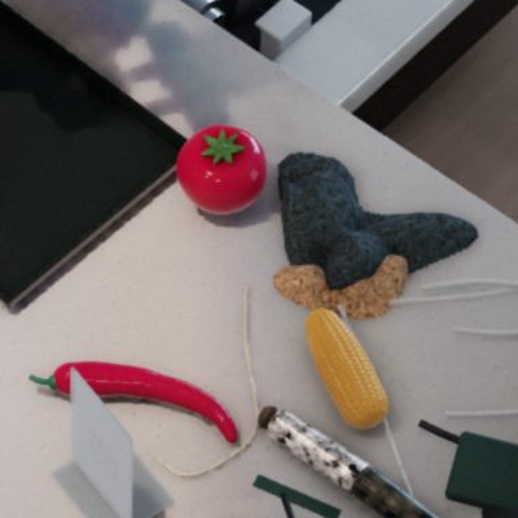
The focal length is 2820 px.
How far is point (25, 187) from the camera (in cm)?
250.5
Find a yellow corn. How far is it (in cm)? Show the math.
Position in the image: (337, 359)
Opposite edges: (314, 310), (375, 425)
Size in pixels = √((375 − 314)² + (425 − 310)²) = 130 px
True size ≈ 11.5 cm
Distance = focal length × true size / size in pixels = 2820 × 11.5 / 130 = 249.5 cm
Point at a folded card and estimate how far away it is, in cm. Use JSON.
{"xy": [106, 458], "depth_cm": 223.3}
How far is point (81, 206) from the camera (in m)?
2.49
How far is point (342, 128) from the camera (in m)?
2.54
